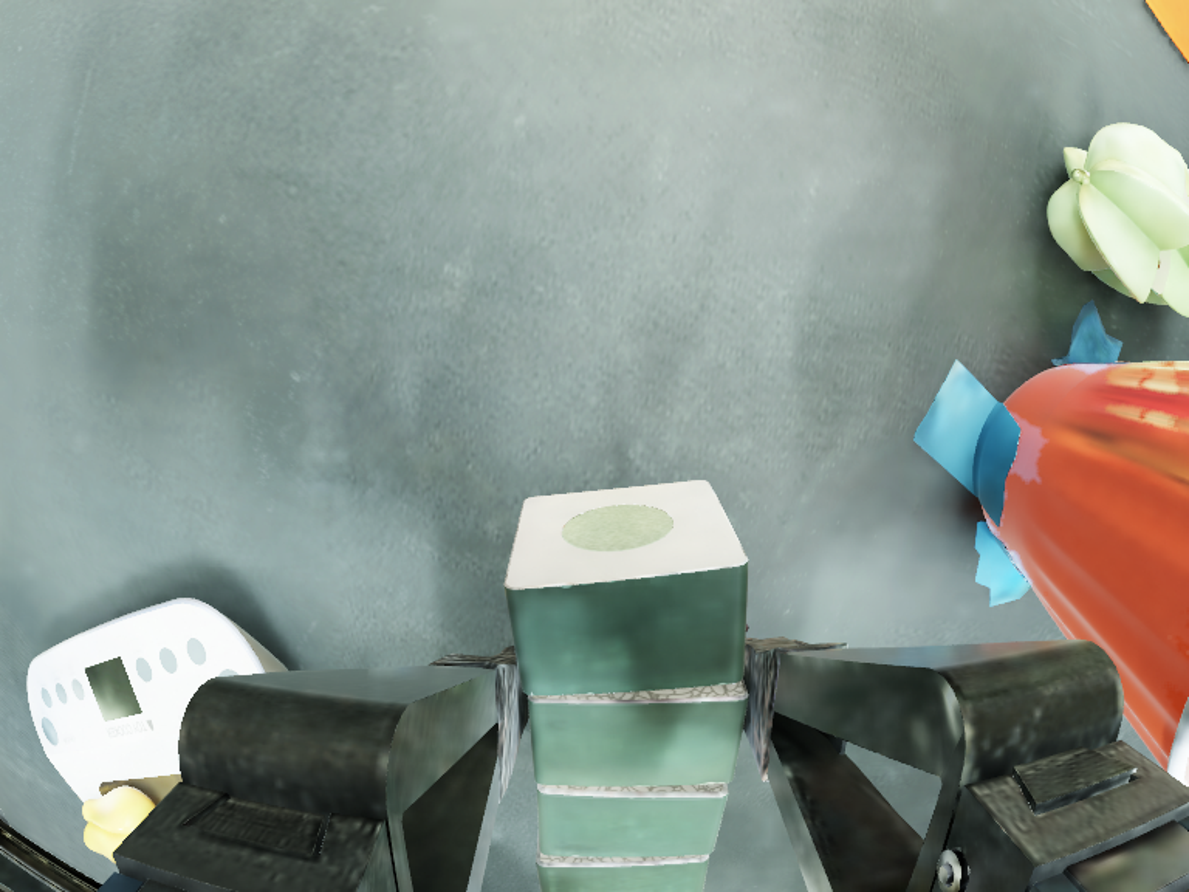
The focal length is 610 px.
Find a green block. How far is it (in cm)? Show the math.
Location: (657, 569)
Endpoints: (506, 599), (747, 579)
Size in pixels = sqrt((747 - 506)**2 + (599 - 579)**2) = 242 px
Physical size ~ 3.6 cm
Distance = focal length * physical size / size in pixels = 610 * 3.6 / 242 = 9.1 cm
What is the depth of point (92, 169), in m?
0.135
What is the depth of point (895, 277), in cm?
14.8
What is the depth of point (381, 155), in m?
0.139
